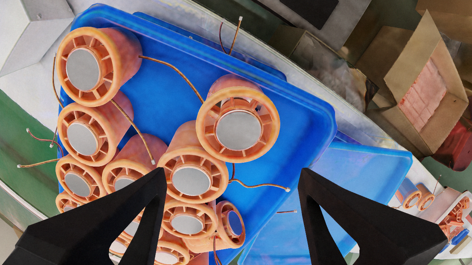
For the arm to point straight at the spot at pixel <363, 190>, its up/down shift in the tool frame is 20.1 centimeters down.
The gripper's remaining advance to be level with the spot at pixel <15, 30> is 11.9 centimeters.
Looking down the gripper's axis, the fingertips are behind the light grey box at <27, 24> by 11.9 centimeters.
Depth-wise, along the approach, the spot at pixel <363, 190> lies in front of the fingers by 16.7 centimeters.
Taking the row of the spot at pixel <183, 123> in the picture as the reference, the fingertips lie below it.
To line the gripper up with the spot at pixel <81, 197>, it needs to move 15.2 centimeters to the left.
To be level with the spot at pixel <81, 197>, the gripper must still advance 4.3 centimeters.
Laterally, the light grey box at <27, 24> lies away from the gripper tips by 24.7 centimeters to the left.
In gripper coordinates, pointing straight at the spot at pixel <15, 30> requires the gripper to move up.
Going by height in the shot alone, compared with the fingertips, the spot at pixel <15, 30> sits higher.
